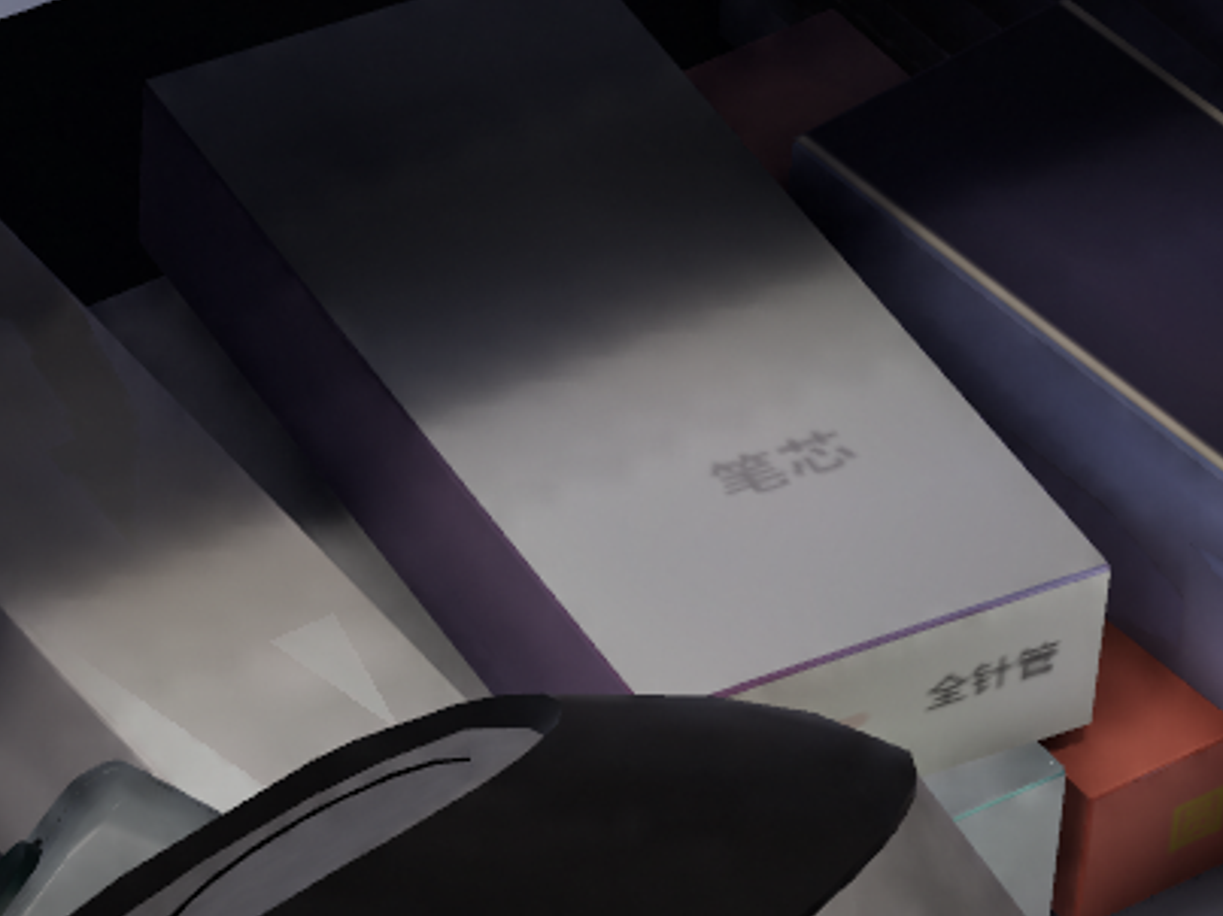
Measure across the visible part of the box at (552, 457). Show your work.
Actual size ≈ 7.6 cm
Edges: (404, 585), (819, 228)
Size in pixels = √((819 − 404)² + (585 − 228)²) = 547 px
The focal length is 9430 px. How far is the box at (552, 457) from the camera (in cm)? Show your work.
Depth = focal length × actual size ÷ size in pixels = 9430 × 7.6 ÷ 547 = 131.0 cm
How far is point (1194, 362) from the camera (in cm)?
124.7
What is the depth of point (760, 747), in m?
0.810
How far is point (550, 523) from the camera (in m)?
1.224
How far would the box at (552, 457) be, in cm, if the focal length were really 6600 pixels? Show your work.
Depth = focal length × actual size ÷ size in pixels = 6600 × 7.6 ÷ 547 = 91.7 cm
